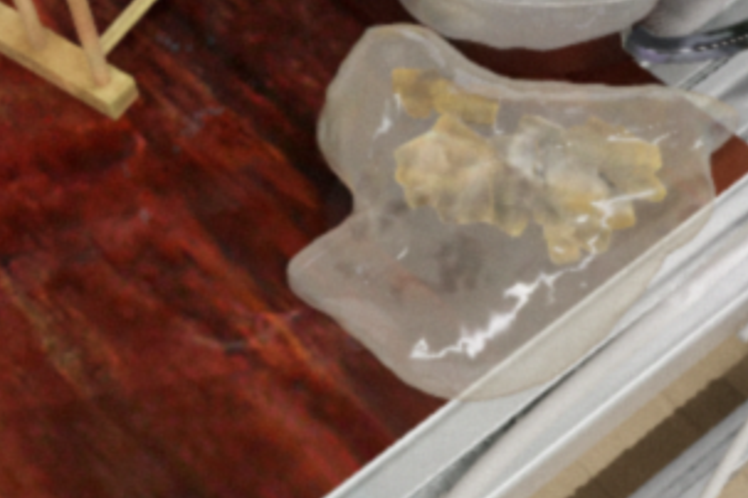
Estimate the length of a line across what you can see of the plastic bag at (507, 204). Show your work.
True span ~ 15.3 cm
Opposite edges: (460, 401), (537, 81)
Span in the image = sqrt((537 - 460)**2 + (401 - 81)**2) = 329 px
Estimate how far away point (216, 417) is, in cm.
59.7
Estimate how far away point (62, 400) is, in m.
0.609
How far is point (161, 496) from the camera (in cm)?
58.1
